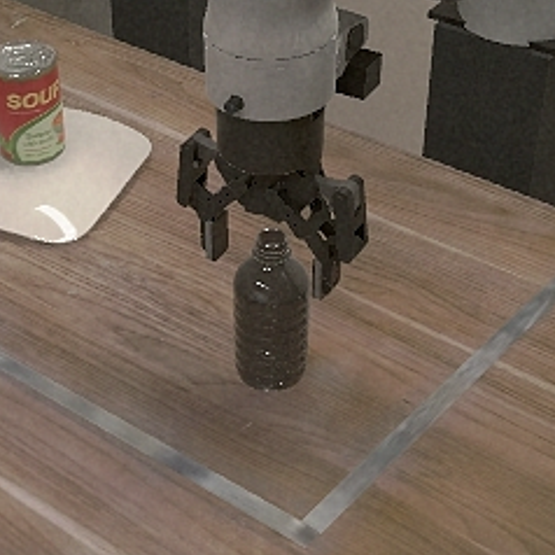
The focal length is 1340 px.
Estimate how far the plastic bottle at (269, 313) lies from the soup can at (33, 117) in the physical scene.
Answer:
14.2 in.
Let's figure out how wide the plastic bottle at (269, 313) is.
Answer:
2.3 in.
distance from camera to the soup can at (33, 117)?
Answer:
49.5 in.
